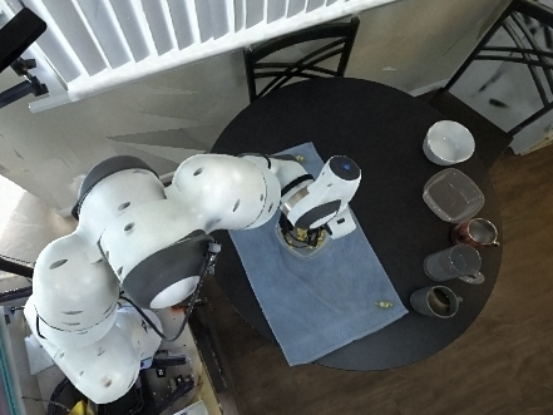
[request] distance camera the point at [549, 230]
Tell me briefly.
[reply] About 2.05 m.
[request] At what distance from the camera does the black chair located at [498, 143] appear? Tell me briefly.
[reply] Estimated at 1.71 m.
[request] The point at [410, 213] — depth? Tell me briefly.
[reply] 1.19 m.
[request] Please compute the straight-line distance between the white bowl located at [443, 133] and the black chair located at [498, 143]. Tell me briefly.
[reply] Close to 0.63 m.
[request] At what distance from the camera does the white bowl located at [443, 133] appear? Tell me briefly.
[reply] Estimated at 1.28 m.
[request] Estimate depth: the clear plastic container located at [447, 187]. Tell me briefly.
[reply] Roughly 1.23 m from the viewpoint.
